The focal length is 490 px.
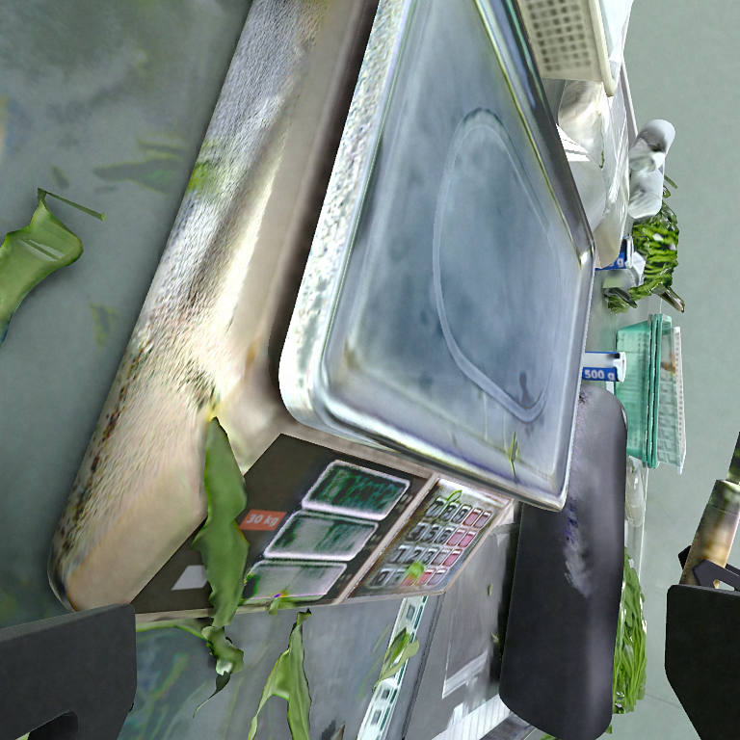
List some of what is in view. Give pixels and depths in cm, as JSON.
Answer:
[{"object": "loose leaf", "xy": [283, 684], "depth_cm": 29.1}, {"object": "weighing scale platform", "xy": [448, 383], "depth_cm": 23.3}, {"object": "green leaf", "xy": [227, 571], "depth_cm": 21.0}]

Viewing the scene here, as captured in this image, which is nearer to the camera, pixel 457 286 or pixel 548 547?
pixel 457 286

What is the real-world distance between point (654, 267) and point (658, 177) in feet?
0.583

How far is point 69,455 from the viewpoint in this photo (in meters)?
0.198

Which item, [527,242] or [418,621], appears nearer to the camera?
[527,242]

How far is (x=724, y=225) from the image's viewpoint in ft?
5.096

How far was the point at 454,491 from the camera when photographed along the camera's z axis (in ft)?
1.046

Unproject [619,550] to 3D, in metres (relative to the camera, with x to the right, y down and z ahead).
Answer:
(0.271, 0.197, 0.531)

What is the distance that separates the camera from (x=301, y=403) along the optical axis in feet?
0.484

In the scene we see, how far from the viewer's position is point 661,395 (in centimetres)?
111.1

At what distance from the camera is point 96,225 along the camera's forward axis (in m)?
0.203

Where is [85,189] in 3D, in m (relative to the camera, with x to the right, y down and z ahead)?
(-0.116, -0.074, 0.199)

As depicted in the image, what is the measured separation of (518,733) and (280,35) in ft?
2.442

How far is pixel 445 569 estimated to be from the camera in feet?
1.272

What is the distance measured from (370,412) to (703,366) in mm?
1652

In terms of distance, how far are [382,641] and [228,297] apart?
12.79 inches

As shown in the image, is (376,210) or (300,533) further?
(300,533)

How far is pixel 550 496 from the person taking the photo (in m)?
0.376
